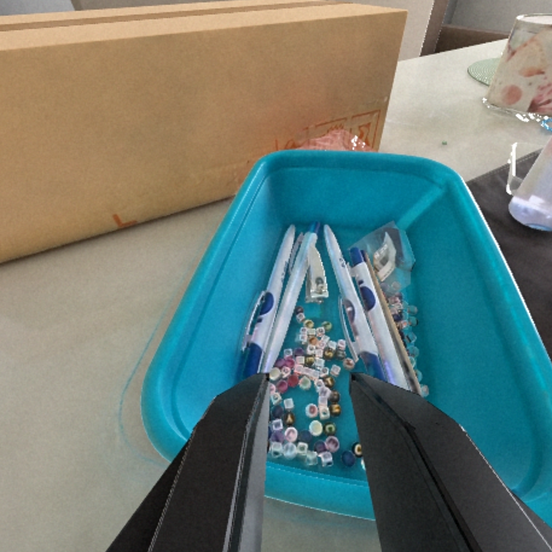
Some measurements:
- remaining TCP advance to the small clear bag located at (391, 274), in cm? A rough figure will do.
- 14 centimeters
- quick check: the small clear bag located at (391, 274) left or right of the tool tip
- right
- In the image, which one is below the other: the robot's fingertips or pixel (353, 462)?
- pixel (353, 462)
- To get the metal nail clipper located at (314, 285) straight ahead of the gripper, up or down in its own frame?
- down
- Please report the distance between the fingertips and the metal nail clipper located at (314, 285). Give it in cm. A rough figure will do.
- 13 centimeters
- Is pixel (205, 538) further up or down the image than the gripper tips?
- down
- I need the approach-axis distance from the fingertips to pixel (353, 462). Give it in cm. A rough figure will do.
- 5 centimeters
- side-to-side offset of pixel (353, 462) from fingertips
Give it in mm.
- 26 millimeters to the right
